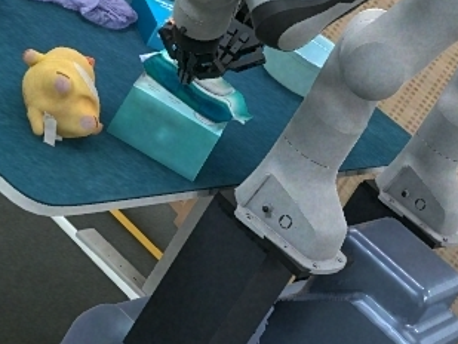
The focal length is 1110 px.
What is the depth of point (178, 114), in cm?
179.5
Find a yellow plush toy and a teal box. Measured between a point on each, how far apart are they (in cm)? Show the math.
Yellow plush toy: at (57, 104), depth ~ 164.6 cm
Teal box: at (191, 137), depth ~ 180.6 cm
Offset in the image plane ~ 18.2 cm
Depth offset = 180.6 - 164.6 = 16.0 cm
Distance = sqrt(offset in the image plane**2 + depth offset**2) = sqrt(18.2**2 + 16.0**2) = 24.2 cm
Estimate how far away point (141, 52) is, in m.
2.20
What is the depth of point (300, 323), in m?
2.00
